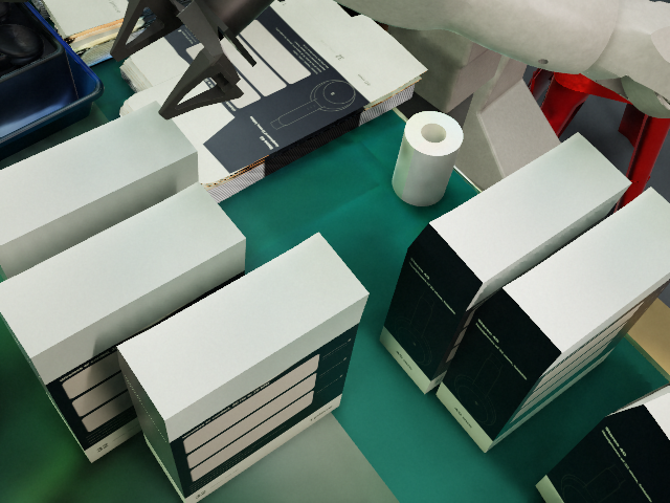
How far do you reckon the spot at pixel [160, 424] is from the black-white box at [503, 352] (centimetres)? Just the number. -> 35.8
Would you say the spot at pixel [179, 477] or the white roll at [420, 178] is farther from the camera? -> white roll at [420, 178]
Of the black-white box at [503, 352] and the spot at pixel [573, 401], is the latter farther from the camera? -> Yep
Now determine: the spot at pixel [598, 43] or the spot at pixel [47, 138], which is farther from the camera? -> spot at pixel [47, 138]
Checking: how far is the spot at pixel [598, 43] from the white roll at [420, 178] (centimetres)? Just the number. -> 39.0
What is the distance between the camera and the spot at pixel [153, 154] (centimetres)? Just the number. -> 82.5
Tell me the distance from the camera to the spot at pixel [160, 424]. Measure in centimetres. Just the number. -> 71.5
